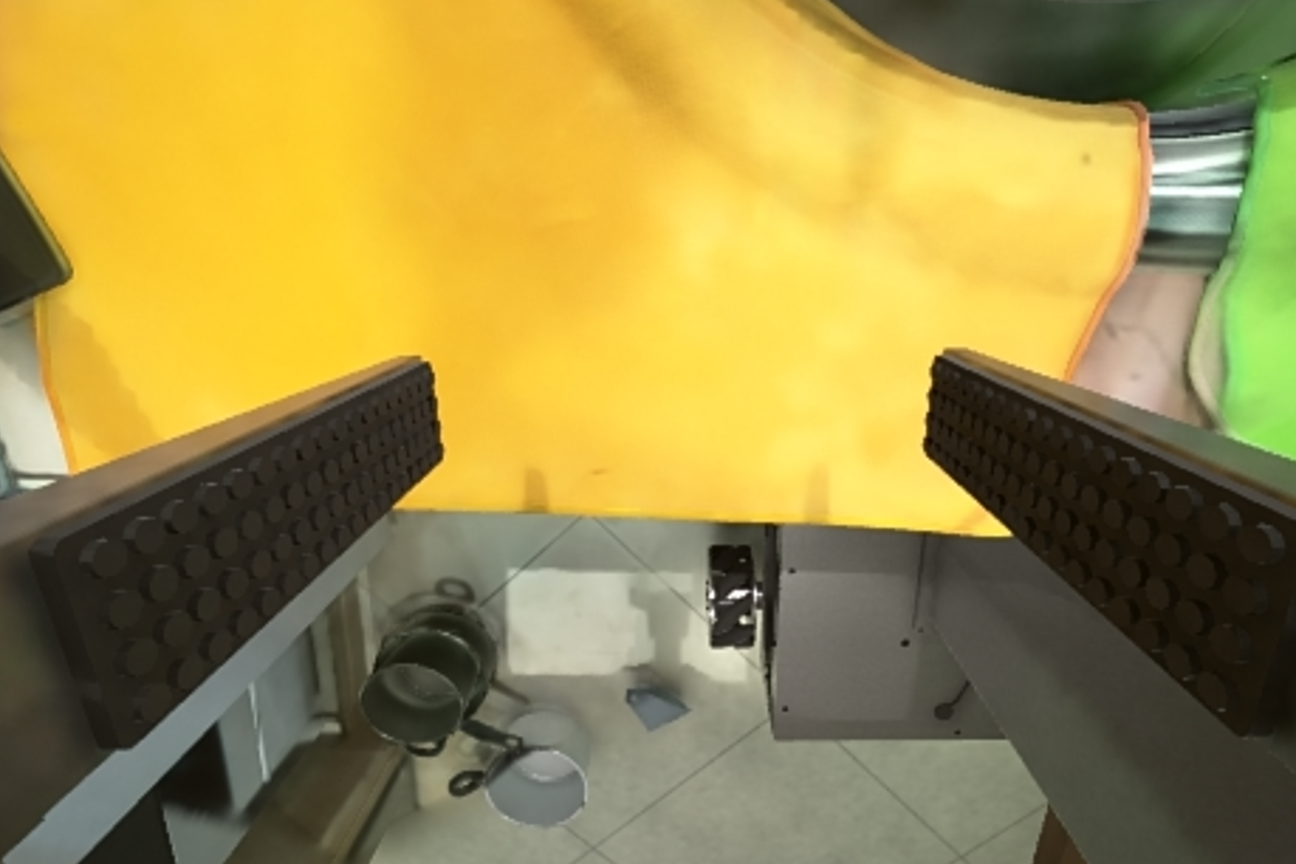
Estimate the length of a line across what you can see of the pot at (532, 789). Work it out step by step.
Physical span ≈ 22.4 cm
Edge pixels: (505, 818), (553, 712)
Apparent span = sqrt((553 - 505)^2 + (818 - 712)^2) = 116 px
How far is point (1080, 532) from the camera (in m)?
0.072
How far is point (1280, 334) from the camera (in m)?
0.202
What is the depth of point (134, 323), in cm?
20.3
